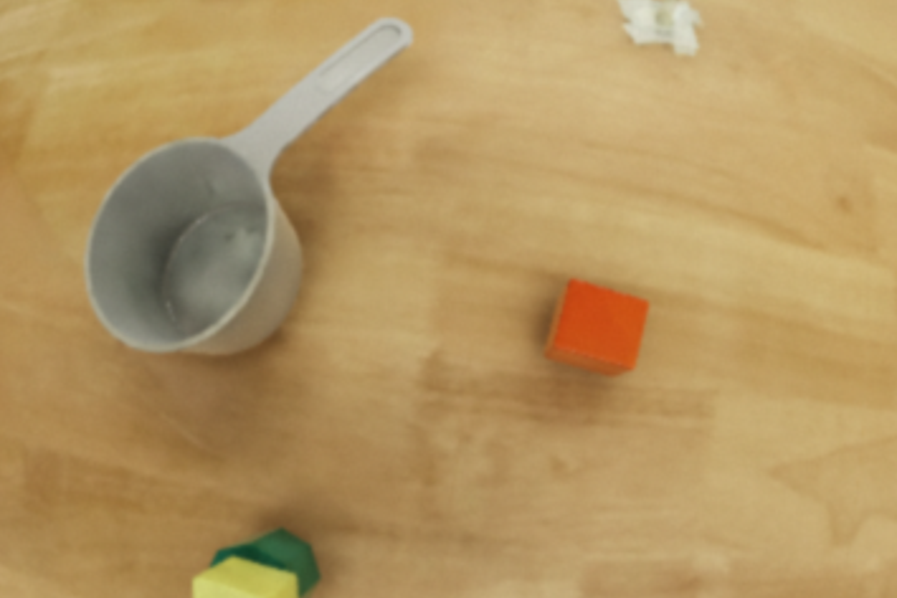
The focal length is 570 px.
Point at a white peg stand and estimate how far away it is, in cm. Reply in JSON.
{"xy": [655, 19], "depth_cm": 25.7}
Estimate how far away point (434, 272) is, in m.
0.25
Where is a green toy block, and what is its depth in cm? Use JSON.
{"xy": [277, 551], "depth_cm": 20.6}
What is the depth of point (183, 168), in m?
0.21
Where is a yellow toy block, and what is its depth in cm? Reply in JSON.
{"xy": [262, 596], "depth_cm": 16.4}
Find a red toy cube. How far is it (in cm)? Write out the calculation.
Location: (584, 333)
Edges: (552, 316), (640, 341)
Size in pixels = sqrt((640 - 552)**2 + (341 - 316)**2) = 91 px
True size ~ 3.5 cm
Distance = focal length * true size / size in pixels = 570 * 3.5 / 91 = 21.9 cm
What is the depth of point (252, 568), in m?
0.19
